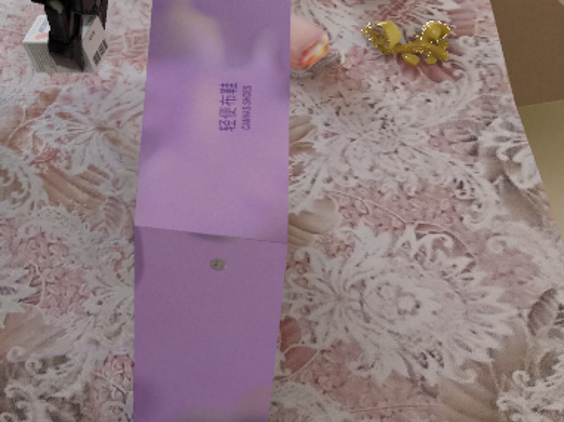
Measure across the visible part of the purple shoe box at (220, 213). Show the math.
Real size ≈ 12.5 cm
Endpoints: (134, 212), (288, 214)
Apparent size = √((288 − 134)² + (214 − 212)²) = 154 px
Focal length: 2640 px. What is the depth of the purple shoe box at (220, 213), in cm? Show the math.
Depth = focal length × real size ÷ apparent size = 2640 × 12.5 ÷ 154 = 214.3 cm
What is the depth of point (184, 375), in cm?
225.1
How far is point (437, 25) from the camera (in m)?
2.652
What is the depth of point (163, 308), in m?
2.196
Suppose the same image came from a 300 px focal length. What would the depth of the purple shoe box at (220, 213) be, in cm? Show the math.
Depth = focal length × real size ÷ apparent size = 300 × 12.5 ÷ 154 = 24.4 cm
